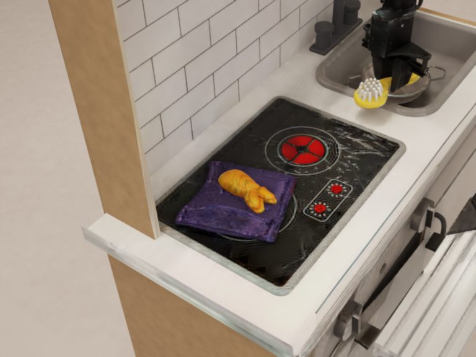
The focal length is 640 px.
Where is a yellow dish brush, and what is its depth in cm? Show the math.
Location: (370, 92)
Endpoints: (354, 92), (388, 92)
Size in pixels = 388 - 354 = 34 px
Actual size ≈ 4.2 cm
Distance from the camera = focal length × actual size / size in pixels = 640 × 4.2 / 34 = 79.1 cm
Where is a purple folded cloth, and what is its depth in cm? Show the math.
Location: (219, 219)
Endpoints: (197, 192), (285, 210)
Size in pixels = √((285 - 197)² + (210 - 192)²) = 90 px
Actual size ≈ 10.0 cm
Distance from the camera = focal length × actual size / size in pixels = 640 × 10.0 / 90 = 71.1 cm
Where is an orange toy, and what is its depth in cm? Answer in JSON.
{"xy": [235, 185], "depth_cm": 71.1}
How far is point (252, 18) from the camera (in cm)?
81.3
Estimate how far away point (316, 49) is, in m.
0.939
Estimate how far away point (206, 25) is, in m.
0.739
